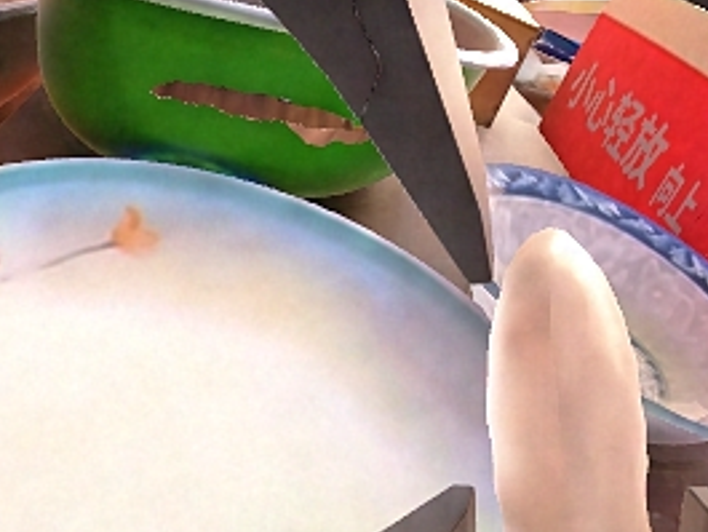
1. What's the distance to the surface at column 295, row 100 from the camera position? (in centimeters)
22.8 cm
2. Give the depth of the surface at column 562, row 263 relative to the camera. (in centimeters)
9.2 cm
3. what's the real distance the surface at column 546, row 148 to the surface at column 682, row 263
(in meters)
0.265 m
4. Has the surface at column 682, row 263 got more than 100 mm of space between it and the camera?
yes
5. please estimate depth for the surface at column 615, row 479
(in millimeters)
78 mm
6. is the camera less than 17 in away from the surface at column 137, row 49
yes
